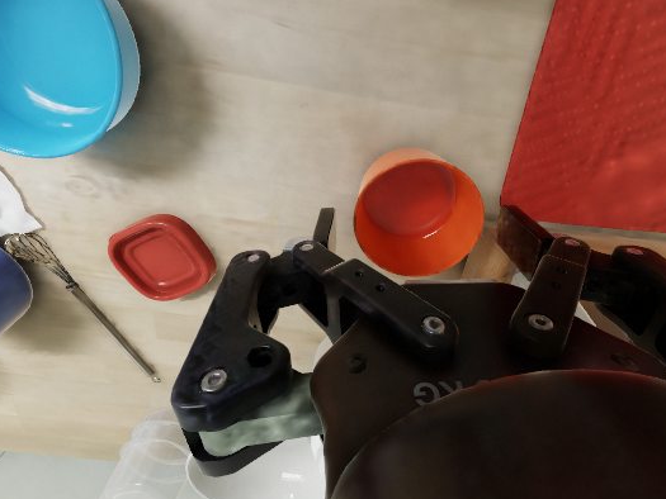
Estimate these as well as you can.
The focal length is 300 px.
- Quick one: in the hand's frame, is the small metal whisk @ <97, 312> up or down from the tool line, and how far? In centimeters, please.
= 11.3 down
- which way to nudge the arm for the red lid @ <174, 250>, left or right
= left
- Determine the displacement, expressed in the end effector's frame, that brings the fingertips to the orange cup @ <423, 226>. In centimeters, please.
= 1.6 to the right; 2.7 down; 3.5 forward
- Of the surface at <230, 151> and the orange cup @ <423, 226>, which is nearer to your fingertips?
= orange cup @ <423, 226>
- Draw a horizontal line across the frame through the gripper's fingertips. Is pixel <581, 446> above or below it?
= below
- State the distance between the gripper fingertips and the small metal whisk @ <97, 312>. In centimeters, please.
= 28.1
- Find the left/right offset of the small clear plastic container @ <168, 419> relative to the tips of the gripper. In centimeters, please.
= 21.9 to the left
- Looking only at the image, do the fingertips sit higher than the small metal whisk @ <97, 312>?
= yes
